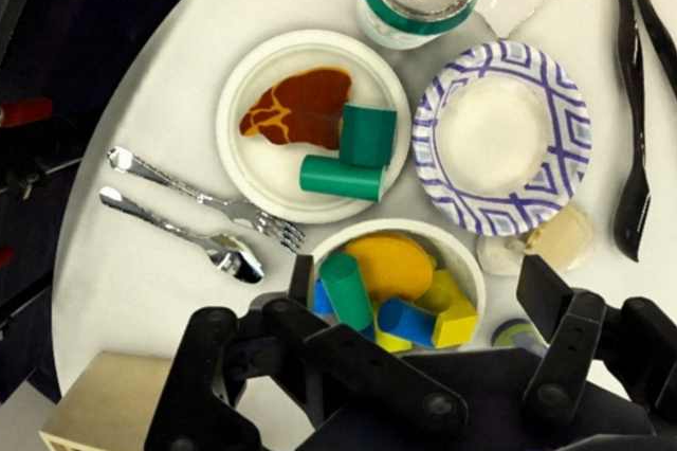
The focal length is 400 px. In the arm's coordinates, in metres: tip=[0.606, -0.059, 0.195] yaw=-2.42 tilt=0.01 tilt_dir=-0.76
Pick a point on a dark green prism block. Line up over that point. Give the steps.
Dark green prism block: at (370, 133)
Spot straight below the gripper: (388, 181)
Gap right in the image ≈ -0.016 m
Gap up in the image ≈ 0.041 m
Image right, in the arm's axes = (cos(yaw), sin(yaw)) = (cos(-2.42), sin(-2.42)) = (-0.751, -0.661)
Image up, in the arm's axes = (-sin(yaw), cos(yaw)) = (0.661, -0.751)
Move = gap right · image right + gap up · image up = -0.016 · (-0.751, -0.661) + 0.041 · (0.661, -0.751) = (0.039, -0.020) m
New position = tip + move = (0.606, -0.059) + (0.039, -0.020) = (0.645, -0.079) m
Length of the move = √(0.039² + (-0.020)²) = 0.044 m
Lined up before the move (within 0.02 m)? 0.044 ≥ 0.02, so no
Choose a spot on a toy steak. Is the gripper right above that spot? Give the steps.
Toy steak: at (302, 95)
Spot straight below the gripper: (388, 181)
Gap right in the image ≈ -0.067 m
Gap up in the image ≈ 0.066 m
Image right, in the arm's axes = (cos(yaw), sin(yaw)) = (cos(-2.42), sin(-2.42)) = (-0.751, -0.661)
Image up, in the arm's axes = (-sin(yaw), cos(yaw)) = (0.661, -0.751)
Move = gap right · image right + gap up · image up = -0.067 · (-0.751, -0.661) + 0.066 · (0.661, -0.751) = (0.094, -0.005) m
New position = tip + move = (0.606, -0.059) + (0.094, -0.005) = (0.700, -0.064) m
Length of the move = √(0.094² + (-0.005)²) = 0.094 m
Lined up (within 0.02 m)? 0.094 ≥ 0.02, so no
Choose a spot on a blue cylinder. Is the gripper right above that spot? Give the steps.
Blue cylinder: at (400, 322)
Spot straight below the gripper: (388, 181)
Gap right in the image ≈ 0.010 m
Gap up in the image ≈ -0.094 m
Image right, in the arm's axes = (cos(yaw), sin(yaw)) = (cos(-2.42), sin(-2.42)) = (-0.751, -0.661)
Image up, in the arm's axes = (-sin(yaw), cos(yaw)) = (0.661, -0.751)
Move = gap right · image right + gap up · image up = 0.010 · (-0.751, -0.661) + (-0.094) · (0.661, -0.751) = (-0.070, 0.064) m
New position = tip + move = (0.606, -0.059) + (-0.070, 0.064) = (0.536, 0.005) m
Length of the move = √((-0.070)² + 0.064²) = 0.095 m
Lined up (within 0.02 m)? 0.095 ≥ 0.02, so no
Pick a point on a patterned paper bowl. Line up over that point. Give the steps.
Patterned paper bowl: at (504, 108)
Spot straight below the gripper: (388, 181)
Gap right in the image ≈ 0.096 m
Gap up in the image ≈ 0.062 m
Image right, in the arm's axes = (cos(yaw), sin(yaw)) = (cos(-2.42), sin(-2.42)) = (-0.751, -0.661)
Image up, in the arm's axes = (-sin(yaw), cos(yaw)) = (0.661, -0.751)
Move = gap right · image right + gap up · image up = 0.096 · (-0.751, -0.661) + 0.062 · (0.661, -0.751) = (-0.031, -0.110) m
New position = tip + move = (0.606, -0.059) + (-0.031, -0.110) = (0.575, -0.169) m
Length of the move = √((-0.031)² + (-0.110)²) = 0.114 m
Lined up before the move (within 0.02 m)? 0.114 ≥ 0.02, so no
